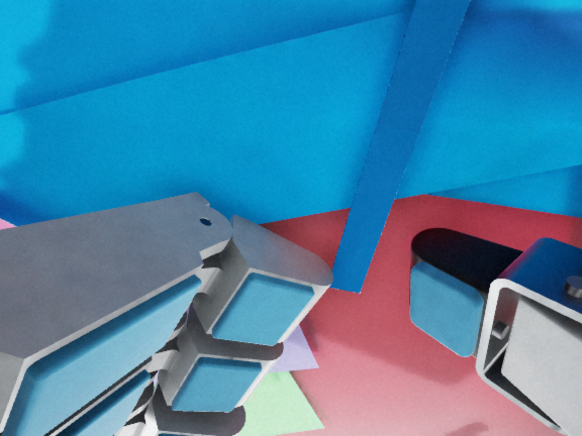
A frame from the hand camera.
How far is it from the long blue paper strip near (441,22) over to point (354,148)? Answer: 32 mm
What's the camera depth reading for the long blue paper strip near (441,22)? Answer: 68 mm
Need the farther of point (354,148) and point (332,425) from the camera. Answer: point (332,425)
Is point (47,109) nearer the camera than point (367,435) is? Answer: yes
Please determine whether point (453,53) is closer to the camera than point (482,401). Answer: yes
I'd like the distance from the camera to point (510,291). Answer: 76 mm
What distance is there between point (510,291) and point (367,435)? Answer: 134 mm
